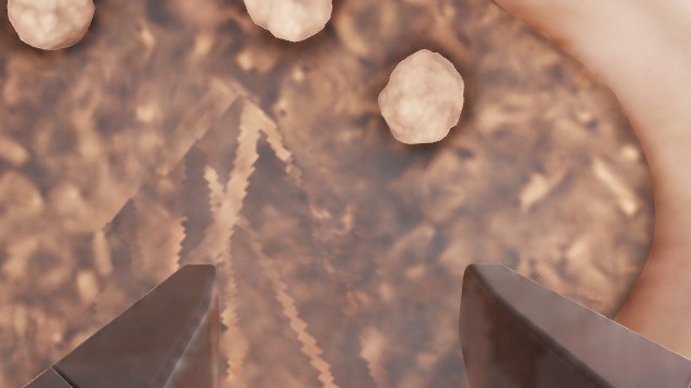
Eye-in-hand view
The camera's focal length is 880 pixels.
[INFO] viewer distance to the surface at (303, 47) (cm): 22
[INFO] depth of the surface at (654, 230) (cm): 22
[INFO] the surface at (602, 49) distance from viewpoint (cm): 21
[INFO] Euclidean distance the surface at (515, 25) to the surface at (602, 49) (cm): 2
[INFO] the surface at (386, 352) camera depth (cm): 22
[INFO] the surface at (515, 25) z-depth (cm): 22
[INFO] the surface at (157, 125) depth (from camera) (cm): 22
